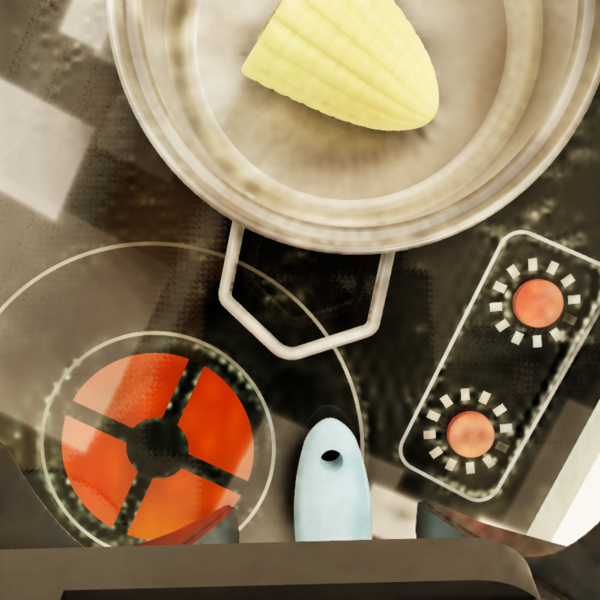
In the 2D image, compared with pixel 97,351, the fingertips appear lower.
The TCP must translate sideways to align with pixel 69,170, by 6.4 centimetres left.
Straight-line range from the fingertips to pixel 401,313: 5.5 centimetres.
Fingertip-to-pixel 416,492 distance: 2.4 centimetres.
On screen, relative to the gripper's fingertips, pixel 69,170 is higher.
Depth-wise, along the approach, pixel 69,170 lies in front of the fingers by 4.3 centimetres.
